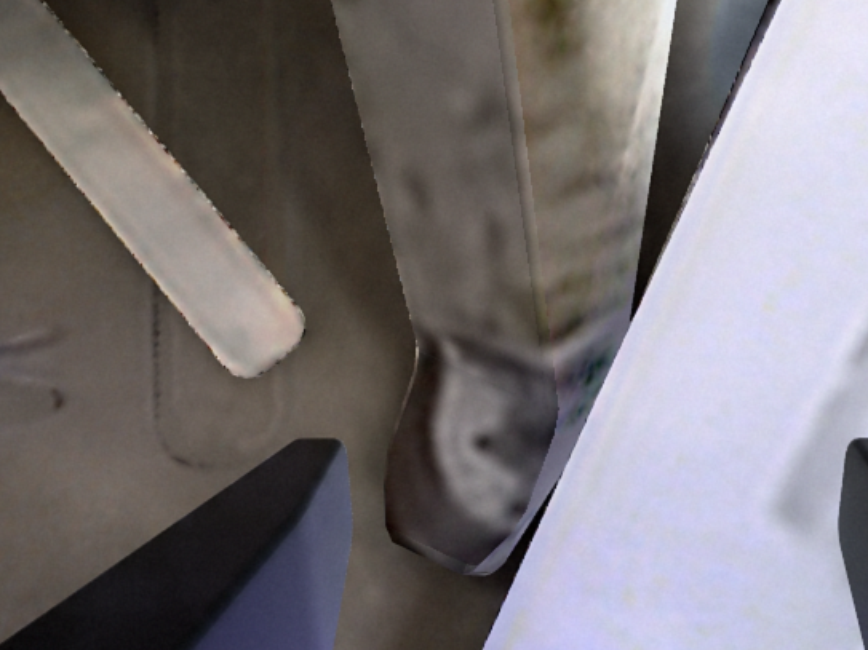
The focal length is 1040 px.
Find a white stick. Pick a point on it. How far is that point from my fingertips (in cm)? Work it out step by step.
Where the fingertips would meet: at (595, 492), depth ≈ 9.1 cm
White stick: at (248, 293), depth ≈ 20.1 cm
Ahead = object depth − fingertip depth = 20.1 − 9.1 = 11.0 cm
Right of the fingertips ≈ -6.3 cm
Down from the fingertips ≈ -1.0 cm
Straight-line distance = √(ahead² + right² + down²) = √(11.0² + (-6.3)² + (-1.0)²) = 12.7 cm
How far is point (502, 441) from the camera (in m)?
0.17
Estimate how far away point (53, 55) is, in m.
0.21
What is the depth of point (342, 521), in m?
0.09
